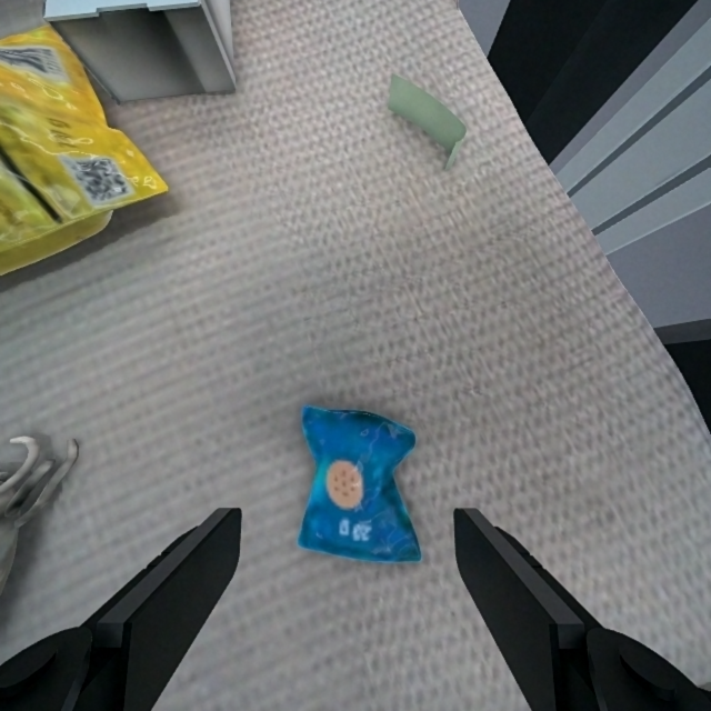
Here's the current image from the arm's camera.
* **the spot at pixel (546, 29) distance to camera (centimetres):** 26
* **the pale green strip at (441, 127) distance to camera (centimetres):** 15
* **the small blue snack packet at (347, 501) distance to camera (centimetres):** 11
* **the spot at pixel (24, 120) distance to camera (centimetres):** 12
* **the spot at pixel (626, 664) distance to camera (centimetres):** 3
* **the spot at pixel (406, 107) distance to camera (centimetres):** 15
